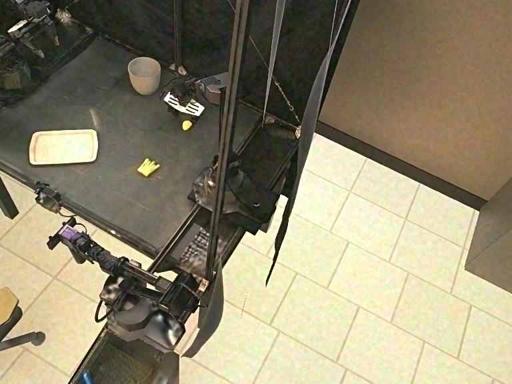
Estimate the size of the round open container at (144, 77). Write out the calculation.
Physical size ~ 14.6 cm
Opposite edges: (144, 57), (144, 94)
Size in pixels = 94 - 57 = 37 px
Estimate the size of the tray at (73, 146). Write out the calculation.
Physical size ~ 23.2 cm
Opposite edges: (29, 148), (97, 145)
Size in pixels = sqrt((97 - 29)**2 + (148 - 145)**2) = 68 px
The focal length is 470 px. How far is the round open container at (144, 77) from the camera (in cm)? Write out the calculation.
Distance = focal length * physical size / size in pixels = 470 * 14.6 / 37 = 185.5 cm
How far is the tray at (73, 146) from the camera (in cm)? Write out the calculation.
Distance = focal length * physical size / size in pixels = 470 * 23.2 / 68 = 160.4 cm
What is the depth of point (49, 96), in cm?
183.6
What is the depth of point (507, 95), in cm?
219.8
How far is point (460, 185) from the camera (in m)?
2.716
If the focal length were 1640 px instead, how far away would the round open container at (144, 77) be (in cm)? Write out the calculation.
Distance = focal length * physical size / size in pixels = 1640 * 14.6 / 37 = 647.1 cm
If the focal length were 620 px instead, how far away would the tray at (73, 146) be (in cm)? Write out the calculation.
Distance = focal length * physical size / size in pixels = 620 * 23.2 / 68 = 211.5 cm
